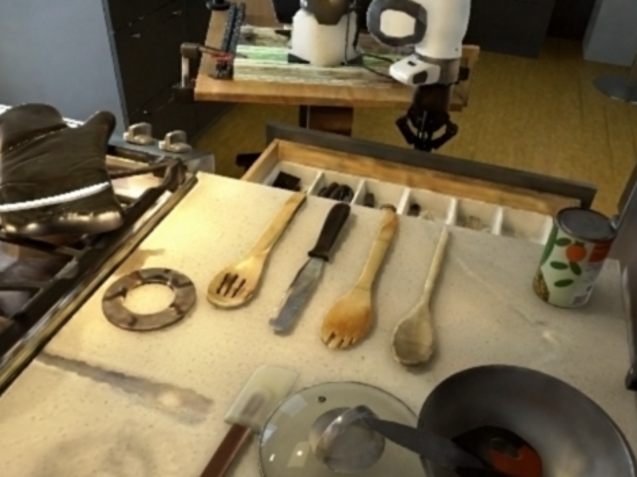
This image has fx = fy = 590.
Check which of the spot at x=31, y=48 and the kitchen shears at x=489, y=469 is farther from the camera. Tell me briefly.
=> The spot at x=31, y=48 is further.
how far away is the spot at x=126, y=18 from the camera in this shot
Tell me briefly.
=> Somewhere near 84.1 in.
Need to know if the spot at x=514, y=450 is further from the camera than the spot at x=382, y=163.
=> no
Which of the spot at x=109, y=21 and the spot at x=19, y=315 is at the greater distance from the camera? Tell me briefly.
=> The spot at x=109, y=21 is the more distant one.
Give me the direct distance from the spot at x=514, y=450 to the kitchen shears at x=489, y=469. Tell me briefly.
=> About 2.9 in apart.
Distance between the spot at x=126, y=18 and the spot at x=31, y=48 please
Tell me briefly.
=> About 15.1 in apart.
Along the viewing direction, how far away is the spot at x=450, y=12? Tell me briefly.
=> 41.3 in or so.
